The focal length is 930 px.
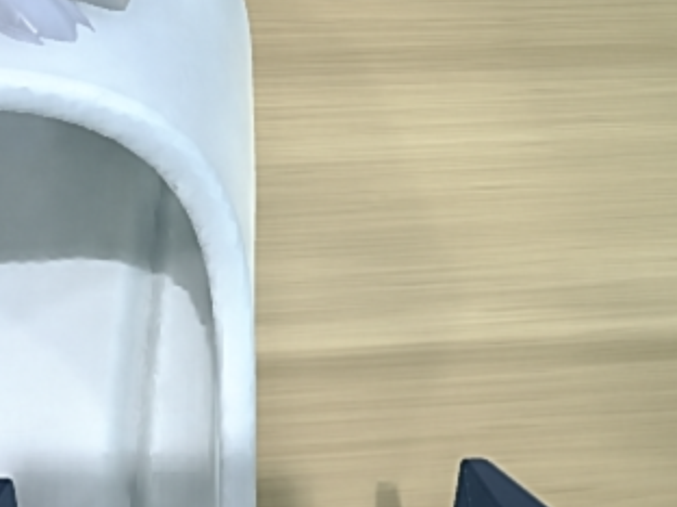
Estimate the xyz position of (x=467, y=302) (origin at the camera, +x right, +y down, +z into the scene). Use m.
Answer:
(0.025, 0.010, 0.187)

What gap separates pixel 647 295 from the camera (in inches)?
7.69

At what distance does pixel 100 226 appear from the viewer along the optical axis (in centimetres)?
15.0

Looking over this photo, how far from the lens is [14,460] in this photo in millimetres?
127

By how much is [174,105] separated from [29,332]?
0.053m

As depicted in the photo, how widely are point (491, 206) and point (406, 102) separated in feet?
0.104

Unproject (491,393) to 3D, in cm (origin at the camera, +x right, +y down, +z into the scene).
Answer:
(2.8, 2.6, 17.7)

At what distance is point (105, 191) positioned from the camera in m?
0.154

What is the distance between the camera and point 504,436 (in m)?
0.172

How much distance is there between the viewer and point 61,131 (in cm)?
15.9

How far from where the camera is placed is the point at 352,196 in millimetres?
196

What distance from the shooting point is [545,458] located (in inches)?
6.74

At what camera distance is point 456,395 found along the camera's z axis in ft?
0.574

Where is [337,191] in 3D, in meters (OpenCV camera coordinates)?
(-0.001, -0.013, 0.196)

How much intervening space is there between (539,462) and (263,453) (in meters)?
0.049

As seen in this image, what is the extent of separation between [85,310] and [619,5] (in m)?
0.164
